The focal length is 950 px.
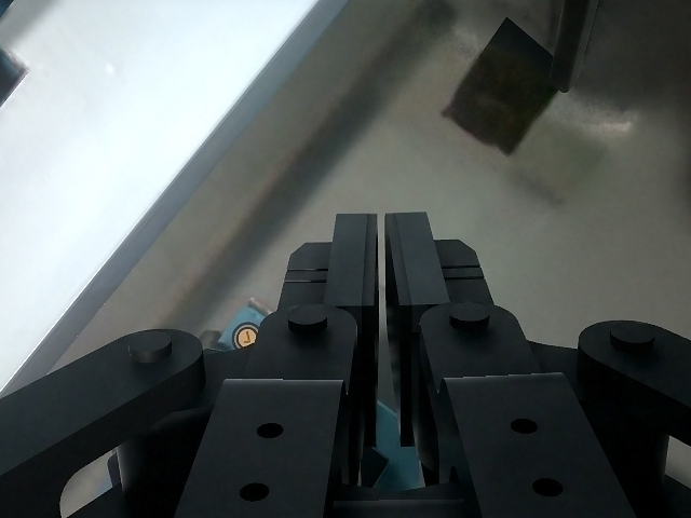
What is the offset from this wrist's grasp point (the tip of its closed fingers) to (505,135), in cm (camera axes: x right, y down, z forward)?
(18.0, -14.8, 94.9)

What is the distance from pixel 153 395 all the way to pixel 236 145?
1.070 meters

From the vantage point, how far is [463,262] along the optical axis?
5.70 inches

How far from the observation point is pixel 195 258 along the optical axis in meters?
1.148

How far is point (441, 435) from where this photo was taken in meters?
0.100

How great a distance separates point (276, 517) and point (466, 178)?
3.431ft

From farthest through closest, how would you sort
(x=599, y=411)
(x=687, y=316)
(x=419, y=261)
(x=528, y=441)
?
1. (x=687, y=316)
2. (x=419, y=261)
3. (x=599, y=411)
4. (x=528, y=441)

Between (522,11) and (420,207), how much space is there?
0.859 ft

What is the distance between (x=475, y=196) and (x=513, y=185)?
45 millimetres

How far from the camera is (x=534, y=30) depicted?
3.659 feet

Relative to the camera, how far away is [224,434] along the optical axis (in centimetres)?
8.7

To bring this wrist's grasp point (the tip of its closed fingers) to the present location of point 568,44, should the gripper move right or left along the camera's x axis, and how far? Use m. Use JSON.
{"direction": "right", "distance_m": 0.220}

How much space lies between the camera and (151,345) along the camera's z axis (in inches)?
4.33

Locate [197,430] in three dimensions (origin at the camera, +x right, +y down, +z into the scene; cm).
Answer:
(-1.7, 2.0, 11.1)

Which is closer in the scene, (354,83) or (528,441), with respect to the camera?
(528,441)

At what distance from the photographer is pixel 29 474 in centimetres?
9.3

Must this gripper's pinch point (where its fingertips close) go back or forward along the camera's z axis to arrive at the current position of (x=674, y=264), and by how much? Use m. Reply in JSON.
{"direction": "forward", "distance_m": 0.898}

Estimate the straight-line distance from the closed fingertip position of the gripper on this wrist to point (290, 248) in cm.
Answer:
97.7

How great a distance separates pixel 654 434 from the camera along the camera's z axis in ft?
0.359

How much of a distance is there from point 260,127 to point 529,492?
1.099 metres

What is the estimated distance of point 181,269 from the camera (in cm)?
114.9

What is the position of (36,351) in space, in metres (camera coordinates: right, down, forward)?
(-0.122, 0.036, 0.375)

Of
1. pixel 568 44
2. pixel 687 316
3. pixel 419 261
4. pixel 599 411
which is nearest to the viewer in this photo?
pixel 599 411

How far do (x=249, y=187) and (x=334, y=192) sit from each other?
0.341ft

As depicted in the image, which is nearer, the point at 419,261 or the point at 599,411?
the point at 599,411

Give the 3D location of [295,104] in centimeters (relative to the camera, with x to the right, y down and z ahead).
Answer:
(-6.1, -18.8, 115.3)

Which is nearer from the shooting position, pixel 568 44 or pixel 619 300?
pixel 568 44
